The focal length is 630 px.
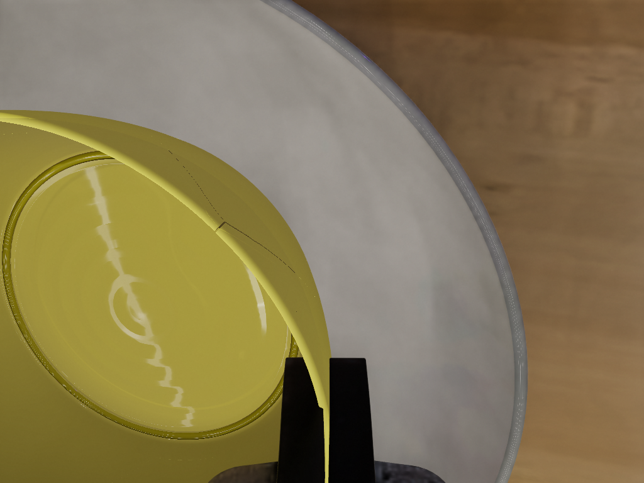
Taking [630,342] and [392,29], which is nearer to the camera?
[392,29]

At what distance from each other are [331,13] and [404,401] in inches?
4.22

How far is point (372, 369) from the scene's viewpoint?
17.7 centimetres

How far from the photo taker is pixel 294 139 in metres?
0.162

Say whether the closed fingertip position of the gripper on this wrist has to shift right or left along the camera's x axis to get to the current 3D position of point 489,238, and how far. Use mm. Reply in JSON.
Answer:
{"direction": "right", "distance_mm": 29}

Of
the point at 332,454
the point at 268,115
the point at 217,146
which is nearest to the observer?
the point at 332,454

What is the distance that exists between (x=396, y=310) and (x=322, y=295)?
0.101 ft

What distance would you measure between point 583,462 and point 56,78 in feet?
0.660

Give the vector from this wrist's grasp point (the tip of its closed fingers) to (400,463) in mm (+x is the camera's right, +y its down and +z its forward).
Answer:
(20, 25, 34)

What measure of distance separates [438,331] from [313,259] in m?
0.052

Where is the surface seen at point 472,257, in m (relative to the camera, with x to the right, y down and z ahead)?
(0.029, 0.003, 0.122)

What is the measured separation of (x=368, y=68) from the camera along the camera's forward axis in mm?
102

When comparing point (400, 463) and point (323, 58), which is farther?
point (400, 463)

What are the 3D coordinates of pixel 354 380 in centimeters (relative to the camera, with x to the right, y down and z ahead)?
(0.6, 2.6, 11.6)

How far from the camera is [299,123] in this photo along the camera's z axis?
15.5cm

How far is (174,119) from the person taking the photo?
17.3 centimetres

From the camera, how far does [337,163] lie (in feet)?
0.518

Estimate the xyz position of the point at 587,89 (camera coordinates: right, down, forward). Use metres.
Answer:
(0.071, -0.040, 0.167)

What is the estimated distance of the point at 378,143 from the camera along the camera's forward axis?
0.133 m

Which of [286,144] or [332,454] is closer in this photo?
[332,454]

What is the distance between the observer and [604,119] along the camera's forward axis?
0.169 m

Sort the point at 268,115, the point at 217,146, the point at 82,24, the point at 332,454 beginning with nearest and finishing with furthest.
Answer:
the point at 332,454
the point at 82,24
the point at 268,115
the point at 217,146

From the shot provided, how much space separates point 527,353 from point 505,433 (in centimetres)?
8.0

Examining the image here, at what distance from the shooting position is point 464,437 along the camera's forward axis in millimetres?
142

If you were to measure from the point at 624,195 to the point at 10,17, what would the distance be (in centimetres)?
16.1

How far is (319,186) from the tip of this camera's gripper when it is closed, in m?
0.064

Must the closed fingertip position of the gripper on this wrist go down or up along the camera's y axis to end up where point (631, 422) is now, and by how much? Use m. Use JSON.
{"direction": "down", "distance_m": 0.026}
